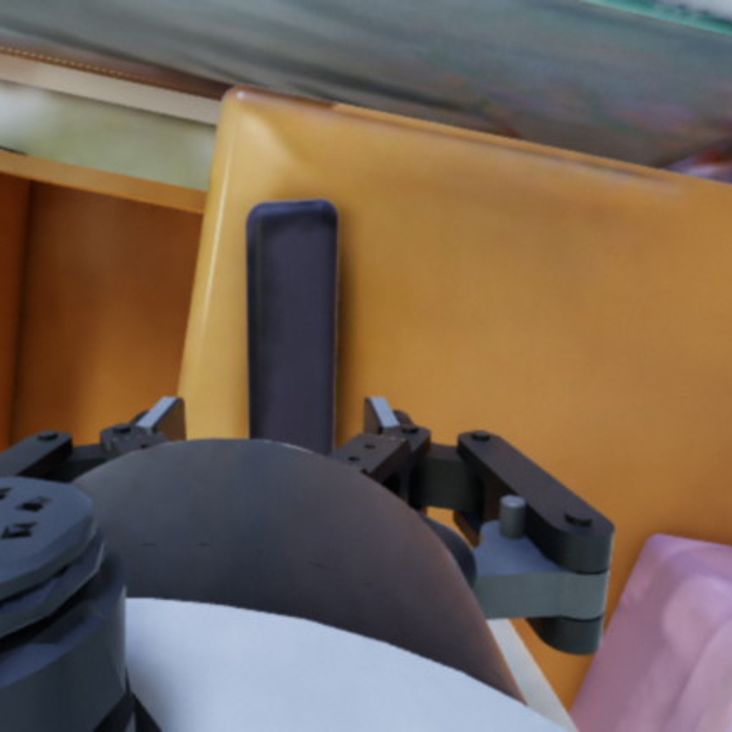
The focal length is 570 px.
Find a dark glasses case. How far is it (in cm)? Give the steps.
Position in the image: (297, 309)
Opposite edges: (247, 327), (337, 327)
Apparent size = 337 - 247 = 90 px
Physical size ≈ 3.8 cm
Distance from the camera = focal length × physical size / apparent size = 570 × 3.8 / 90 = 24.1 cm
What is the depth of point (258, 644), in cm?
2.8
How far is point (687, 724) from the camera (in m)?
0.20
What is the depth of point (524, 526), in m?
0.12
